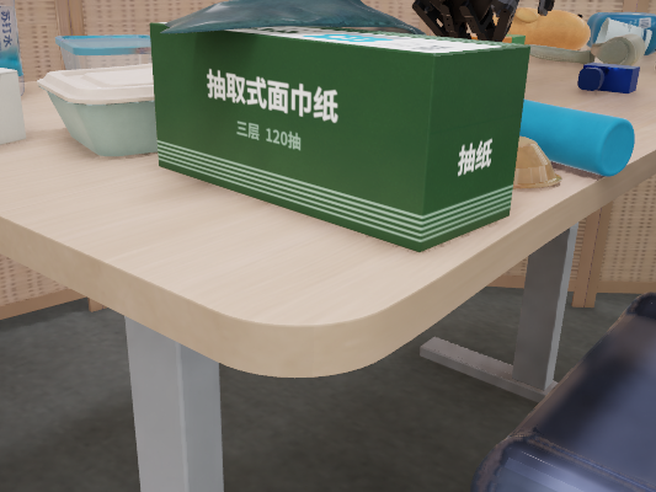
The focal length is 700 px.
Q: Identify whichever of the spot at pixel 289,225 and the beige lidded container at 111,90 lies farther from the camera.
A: the beige lidded container at 111,90
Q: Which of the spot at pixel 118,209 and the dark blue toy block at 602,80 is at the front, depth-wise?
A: the spot at pixel 118,209
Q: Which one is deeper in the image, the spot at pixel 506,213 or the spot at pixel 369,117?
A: the spot at pixel 506,213
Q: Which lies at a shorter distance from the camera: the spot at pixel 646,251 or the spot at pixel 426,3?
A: the spot at pixel 426,3
